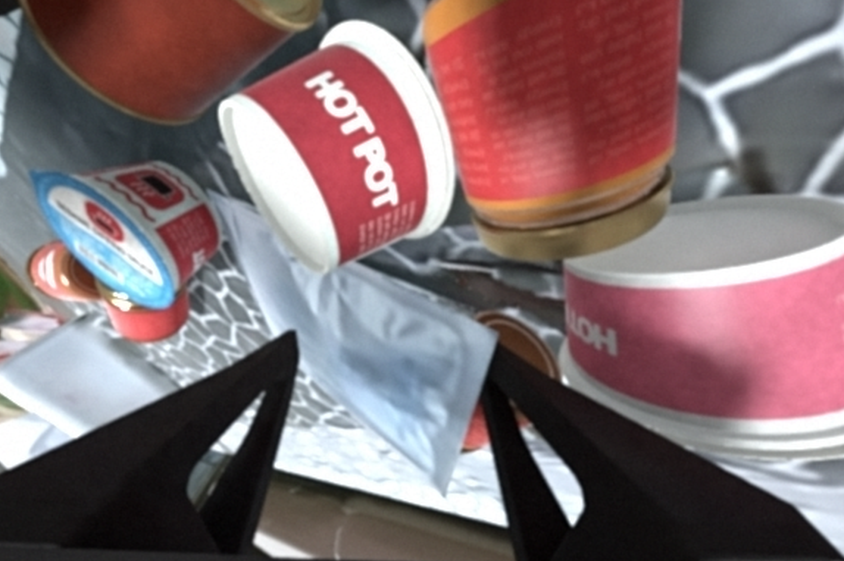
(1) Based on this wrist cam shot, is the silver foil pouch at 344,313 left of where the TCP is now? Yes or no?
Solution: yes
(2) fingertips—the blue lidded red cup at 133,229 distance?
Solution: 12.8 centimeters
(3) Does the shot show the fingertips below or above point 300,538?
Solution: above
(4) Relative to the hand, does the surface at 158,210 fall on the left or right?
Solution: left
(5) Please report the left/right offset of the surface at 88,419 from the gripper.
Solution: left: 31.7 centimeters
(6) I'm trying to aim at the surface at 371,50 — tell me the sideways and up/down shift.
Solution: left: 0.5 centimeters; up: 9.0 centimeters
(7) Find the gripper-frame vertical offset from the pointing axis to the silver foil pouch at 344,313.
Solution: up: 0.2 centimeters
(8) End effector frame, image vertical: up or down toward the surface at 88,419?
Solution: down
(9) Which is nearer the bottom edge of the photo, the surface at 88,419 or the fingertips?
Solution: the surface at 88,419
